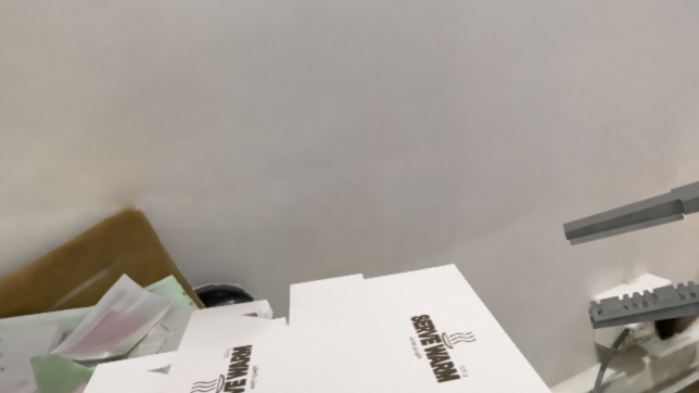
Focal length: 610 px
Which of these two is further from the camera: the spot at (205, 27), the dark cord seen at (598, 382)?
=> dark cord seen at (598, 382)
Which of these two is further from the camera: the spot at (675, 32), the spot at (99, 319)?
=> spot at (675, 32)
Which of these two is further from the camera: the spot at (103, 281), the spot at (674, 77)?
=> spot at (674, 77)
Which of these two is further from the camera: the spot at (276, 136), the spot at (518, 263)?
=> spot at (518, 263)
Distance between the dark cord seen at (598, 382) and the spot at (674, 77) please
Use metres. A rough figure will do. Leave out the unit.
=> 0.47
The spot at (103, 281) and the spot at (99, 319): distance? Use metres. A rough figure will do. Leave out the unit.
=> 0.06
